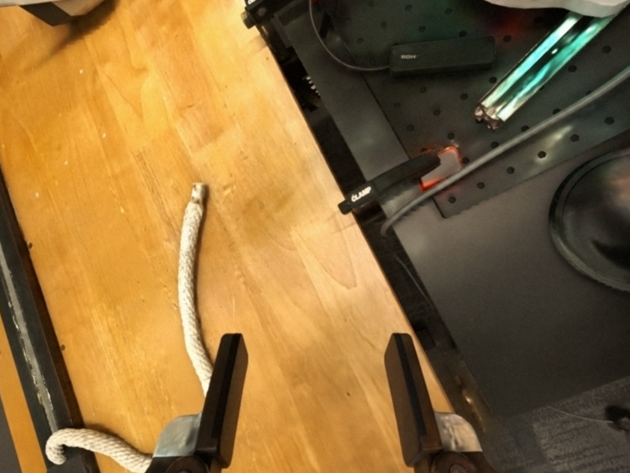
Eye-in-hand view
between the small black box @ (472,58) and the white rope @ (187,303) which is further from camera
=> The more distant is the white rope.
How much distance separates the camera from the point at (196,106)?
=> Estimated at 35.4 cm.
Estimate depth: the point at (456,314).
=> Close to 26.4 cm.
Is the point at (550,198) in excess of 50 cm from the lens? (Y/N)
=> N
Pick the farther one: the point at (461,236) or the point at (175,39).
=> The farther one is the point at (175,39).
Between the small black box @ (472,58) and the point at (628,330), how far is it?
=> About 25.2 cm apart.
